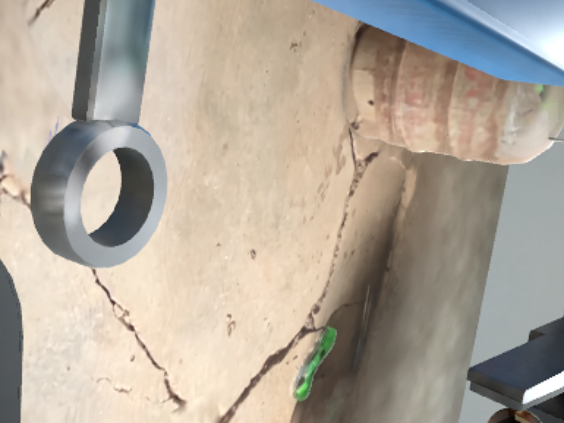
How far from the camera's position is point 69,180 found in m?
0.104

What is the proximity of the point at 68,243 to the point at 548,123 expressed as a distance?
1590 millimetres

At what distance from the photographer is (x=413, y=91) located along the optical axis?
1628 mm

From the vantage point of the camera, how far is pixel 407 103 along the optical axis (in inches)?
64.76

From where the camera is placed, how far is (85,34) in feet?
0.356

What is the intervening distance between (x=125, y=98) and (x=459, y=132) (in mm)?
1558

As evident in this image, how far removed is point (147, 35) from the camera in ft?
0.377

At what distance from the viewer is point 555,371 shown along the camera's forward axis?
9.64 inches

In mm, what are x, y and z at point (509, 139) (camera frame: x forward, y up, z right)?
(1573, 143, 453)

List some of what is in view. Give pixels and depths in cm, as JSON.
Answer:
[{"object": "silver wrench", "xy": [59, 218], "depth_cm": 10.5}, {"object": "brown metal nut", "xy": [532, 422], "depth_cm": 23.4}]

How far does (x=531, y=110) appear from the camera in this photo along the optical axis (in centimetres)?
153.9

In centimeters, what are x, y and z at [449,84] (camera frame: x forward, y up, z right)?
(157.6, 25.7, 33.5)

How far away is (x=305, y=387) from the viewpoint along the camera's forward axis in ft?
6.057
